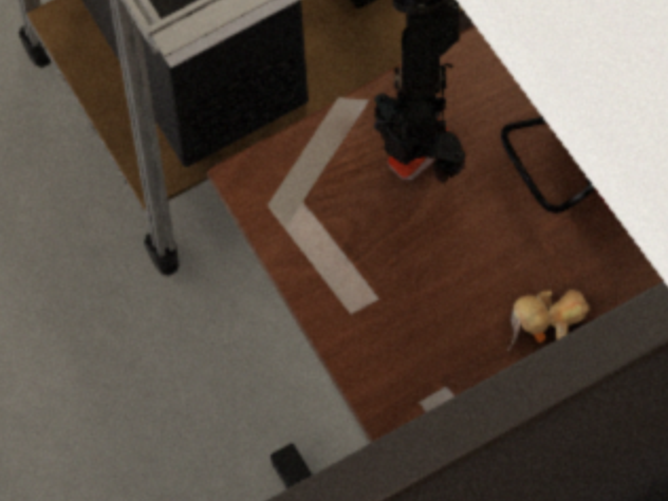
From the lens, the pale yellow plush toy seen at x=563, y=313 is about three hundred eighty-five centimetres away.
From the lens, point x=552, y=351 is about three hundred fifty-eight centimetres away.
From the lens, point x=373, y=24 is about four hundred sixty-seven centimetres away.
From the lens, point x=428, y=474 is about three hundred fifty-four centimetres away.
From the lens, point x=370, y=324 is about three hundred eighty-seven centimetres away.
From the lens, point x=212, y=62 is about four hundred forty centimetres away.
